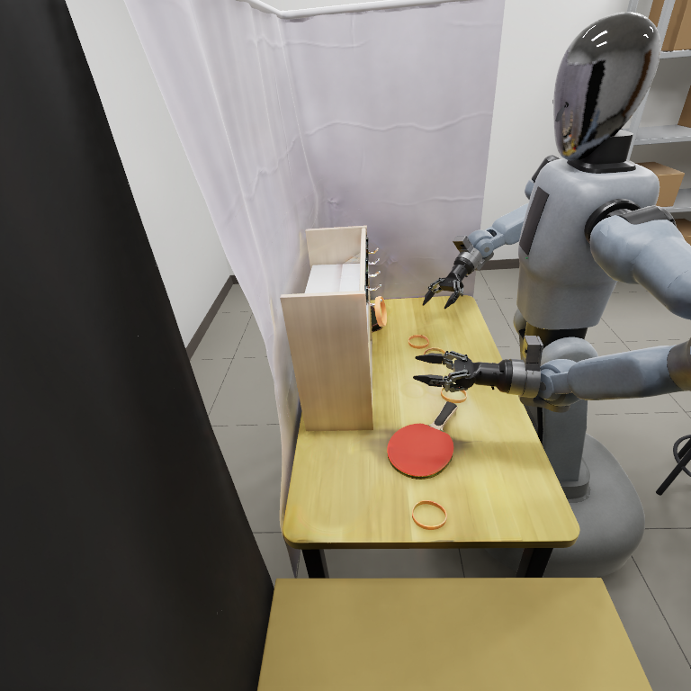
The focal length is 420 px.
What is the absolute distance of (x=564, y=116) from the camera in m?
0.84

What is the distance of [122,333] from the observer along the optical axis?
0.37m

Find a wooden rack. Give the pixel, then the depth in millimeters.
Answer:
(327,358), 954 millimeters

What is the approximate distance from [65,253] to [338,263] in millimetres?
964

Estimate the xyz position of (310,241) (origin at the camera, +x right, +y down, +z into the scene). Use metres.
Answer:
(-0.100, -0.300, 1.204)

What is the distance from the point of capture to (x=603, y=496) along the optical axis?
139.6 centimetres

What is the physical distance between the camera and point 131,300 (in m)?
0.38

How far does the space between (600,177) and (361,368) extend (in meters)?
0.63

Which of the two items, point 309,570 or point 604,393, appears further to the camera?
point 309,570

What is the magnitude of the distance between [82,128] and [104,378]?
197 mm

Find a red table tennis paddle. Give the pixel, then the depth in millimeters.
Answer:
[418,459], 978 millimeters

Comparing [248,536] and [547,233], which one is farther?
[547,233]

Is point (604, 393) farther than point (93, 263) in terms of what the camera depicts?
Yes

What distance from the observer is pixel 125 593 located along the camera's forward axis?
36.8 cm

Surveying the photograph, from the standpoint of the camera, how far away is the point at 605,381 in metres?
0.70

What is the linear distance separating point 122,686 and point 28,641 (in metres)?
0.14

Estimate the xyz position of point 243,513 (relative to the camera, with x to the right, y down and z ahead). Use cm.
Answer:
(-16.8, 27.5, 68.5)

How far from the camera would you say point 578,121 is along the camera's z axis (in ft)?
2.70

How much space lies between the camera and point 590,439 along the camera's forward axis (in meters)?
1.60
